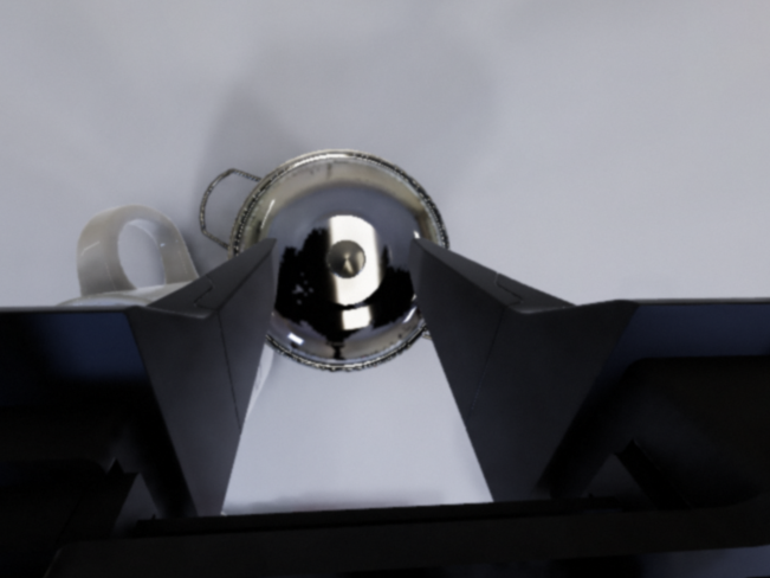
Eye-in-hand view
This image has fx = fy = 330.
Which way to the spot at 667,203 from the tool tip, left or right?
Right, that's it.
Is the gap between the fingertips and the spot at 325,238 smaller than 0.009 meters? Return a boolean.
False
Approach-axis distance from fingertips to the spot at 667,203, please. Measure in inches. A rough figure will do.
4 inches.
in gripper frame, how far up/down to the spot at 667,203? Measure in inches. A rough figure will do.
The gripper should go 1 inch down.
